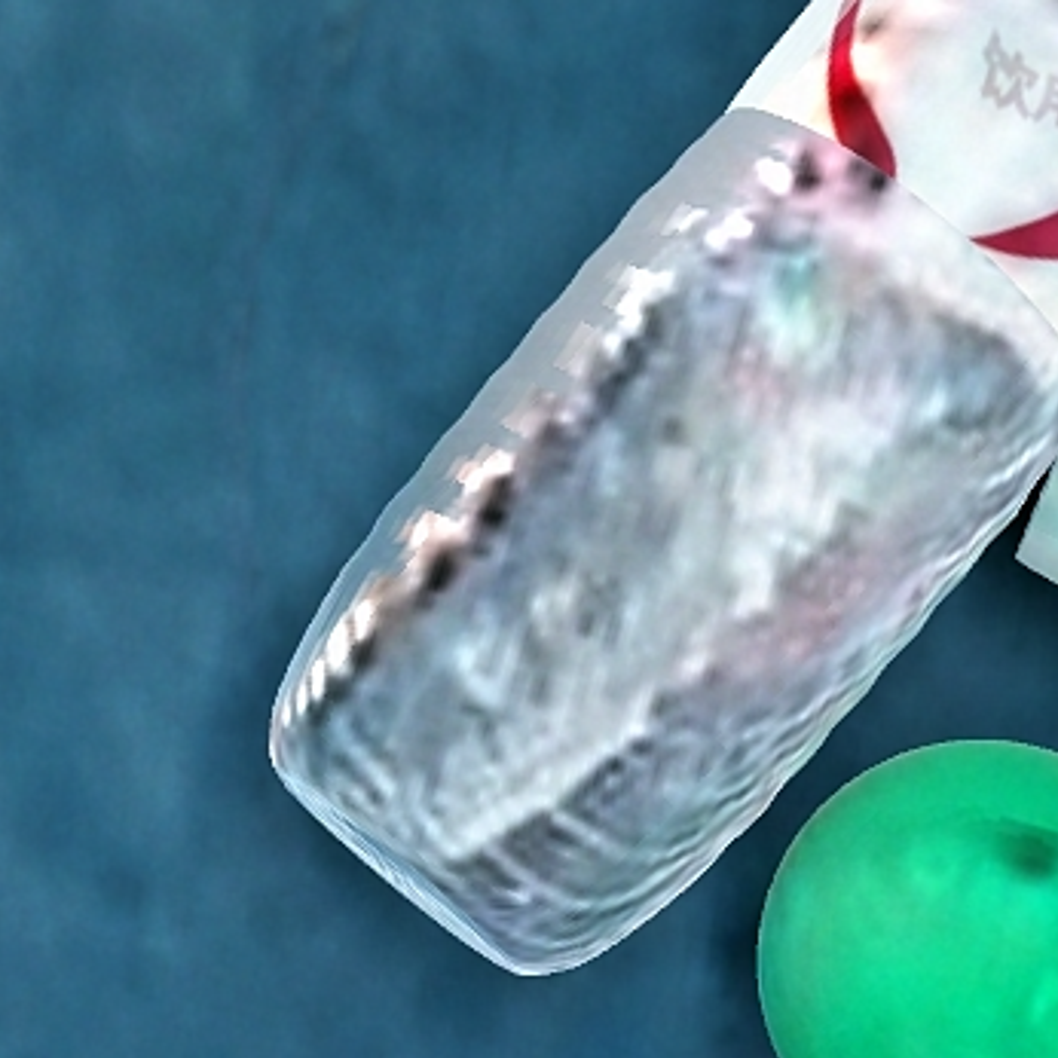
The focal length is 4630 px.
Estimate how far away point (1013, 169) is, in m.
0.641
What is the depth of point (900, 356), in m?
0.636
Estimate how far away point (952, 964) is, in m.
0.626
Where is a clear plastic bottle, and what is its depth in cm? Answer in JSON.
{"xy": [778, 395], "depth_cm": 63.4}
